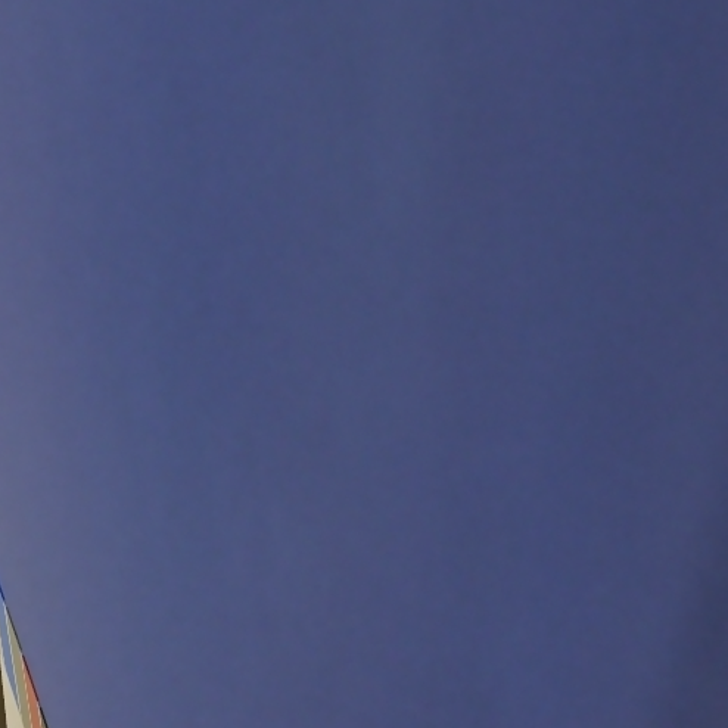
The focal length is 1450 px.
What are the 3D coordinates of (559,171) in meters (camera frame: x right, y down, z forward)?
(0.012, -0.012, 0.090)

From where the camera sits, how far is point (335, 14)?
112mm

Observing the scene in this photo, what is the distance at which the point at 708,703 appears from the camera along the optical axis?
8.2cm

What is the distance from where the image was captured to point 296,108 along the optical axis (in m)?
0.119

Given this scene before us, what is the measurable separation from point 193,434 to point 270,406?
2.0 centimetres

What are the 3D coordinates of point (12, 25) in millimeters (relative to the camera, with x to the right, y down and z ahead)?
(-49, -47, 201)

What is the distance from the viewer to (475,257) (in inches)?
3.84

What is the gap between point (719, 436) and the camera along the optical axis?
0.262ft

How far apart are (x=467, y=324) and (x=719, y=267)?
0.023 m

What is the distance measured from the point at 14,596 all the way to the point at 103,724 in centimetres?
6.6

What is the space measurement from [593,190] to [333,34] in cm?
3.3

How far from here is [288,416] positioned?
12.4 centimetres

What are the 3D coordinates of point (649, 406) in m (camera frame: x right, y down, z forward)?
(0.016, 0.002, 0.084)

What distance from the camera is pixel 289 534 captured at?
125 mm

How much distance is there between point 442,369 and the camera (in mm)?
102

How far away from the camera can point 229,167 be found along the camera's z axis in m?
0.132
